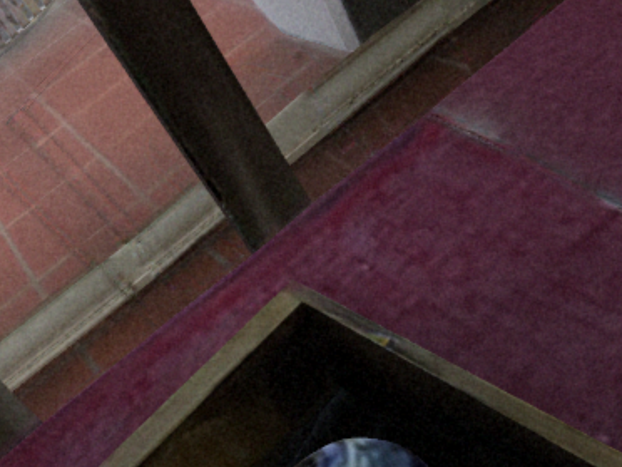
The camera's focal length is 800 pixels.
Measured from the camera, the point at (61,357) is 166.1 cm away.
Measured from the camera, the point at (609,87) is 36.5 cm away.
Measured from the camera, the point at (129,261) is 172.1 cm away.
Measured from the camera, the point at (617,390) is 26.0 cm away.
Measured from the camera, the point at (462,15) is 193.0 cm away.
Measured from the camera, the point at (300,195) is 48.1 cm away.
